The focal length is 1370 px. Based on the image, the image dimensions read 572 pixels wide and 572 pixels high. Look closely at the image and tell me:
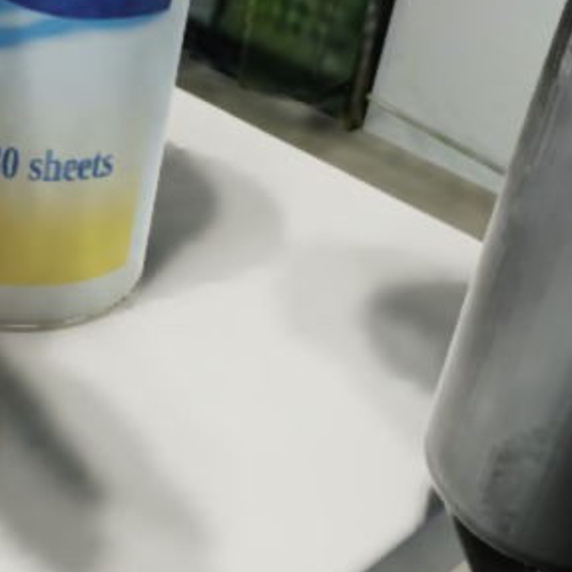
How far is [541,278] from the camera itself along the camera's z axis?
36.1cm

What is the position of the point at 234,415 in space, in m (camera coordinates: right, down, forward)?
(-0.017, 0.044, 0.462)

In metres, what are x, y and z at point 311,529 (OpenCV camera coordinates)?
(0.008, 0.075, 0.420)

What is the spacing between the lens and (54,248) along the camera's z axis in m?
0.463

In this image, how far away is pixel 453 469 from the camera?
39.7 cm

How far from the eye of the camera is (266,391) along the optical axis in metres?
0.478

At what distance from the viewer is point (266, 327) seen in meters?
0.514

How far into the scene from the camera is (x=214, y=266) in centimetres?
54.6

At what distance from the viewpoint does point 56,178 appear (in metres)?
0.448

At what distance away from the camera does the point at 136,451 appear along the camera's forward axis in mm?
434

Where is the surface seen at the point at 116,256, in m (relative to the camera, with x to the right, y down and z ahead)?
(-0.060, -0.011, 0.485)

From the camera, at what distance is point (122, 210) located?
475 millimetres
